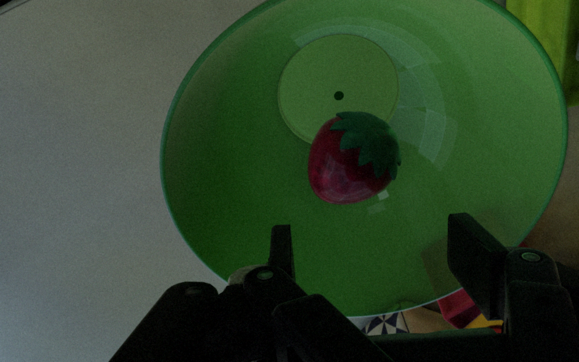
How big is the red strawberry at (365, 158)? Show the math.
Actual size ≈ 4.6 cm
Endpoints: (308, 158), (401, 158)
Apparent size = 401 − 308 = 93 px
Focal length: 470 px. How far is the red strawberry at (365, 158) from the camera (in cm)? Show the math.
Depth = focal length × actual size ÷ apparent size = 470 × 4.6 ÷ 93 = 23.2 cm
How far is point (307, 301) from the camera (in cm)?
10.2
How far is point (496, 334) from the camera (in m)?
0.099
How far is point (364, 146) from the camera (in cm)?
21.9
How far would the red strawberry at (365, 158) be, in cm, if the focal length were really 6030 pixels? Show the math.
Depth = focal length × actual size ÷ apparent size = 6030 × 4.6 ÷ 93 = 298.3 cm
